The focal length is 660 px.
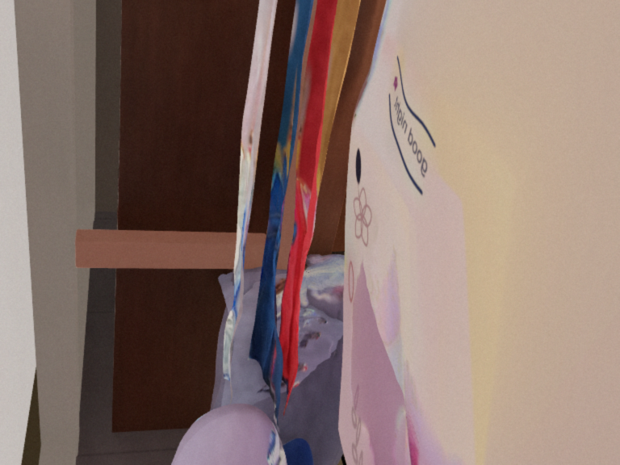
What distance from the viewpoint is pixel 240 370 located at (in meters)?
0.771

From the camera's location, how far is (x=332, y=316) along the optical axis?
83.5 centimetres

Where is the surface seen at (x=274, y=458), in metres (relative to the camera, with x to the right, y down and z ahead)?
(-0.037, 0.232, 0.678)

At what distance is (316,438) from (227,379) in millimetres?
213

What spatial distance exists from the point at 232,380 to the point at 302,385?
126 millimetres

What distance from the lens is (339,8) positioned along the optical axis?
60.2 centimetres

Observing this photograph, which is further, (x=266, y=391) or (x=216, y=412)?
(x=266, y=391)

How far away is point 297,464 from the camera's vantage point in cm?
84.7

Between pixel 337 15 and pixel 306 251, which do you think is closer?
pixel 337 15

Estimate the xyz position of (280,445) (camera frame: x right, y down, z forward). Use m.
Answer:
(-0.032, 0.228, 0.706)

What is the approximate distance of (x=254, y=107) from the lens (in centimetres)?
60.0

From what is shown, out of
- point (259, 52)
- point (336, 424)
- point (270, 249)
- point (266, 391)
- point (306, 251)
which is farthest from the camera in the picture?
point (336, 424)

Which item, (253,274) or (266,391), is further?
(253,274)

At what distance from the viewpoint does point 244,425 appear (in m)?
0.661

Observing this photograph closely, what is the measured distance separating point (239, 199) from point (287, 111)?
10.5 centimetres

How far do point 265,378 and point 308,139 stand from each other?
28.6cm

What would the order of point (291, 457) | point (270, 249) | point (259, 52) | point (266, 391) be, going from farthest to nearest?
point (291, 457) → point (266, 391) → point (270, 249) → point (259, 52)

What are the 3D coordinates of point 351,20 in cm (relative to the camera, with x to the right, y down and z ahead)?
(3.7, -18.7, 58.0)

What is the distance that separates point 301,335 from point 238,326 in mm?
77

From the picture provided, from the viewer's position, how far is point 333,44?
0.617 metres

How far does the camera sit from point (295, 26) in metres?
0.573

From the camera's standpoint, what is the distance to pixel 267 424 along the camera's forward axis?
68.6 centimetres

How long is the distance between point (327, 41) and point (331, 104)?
0.206ft
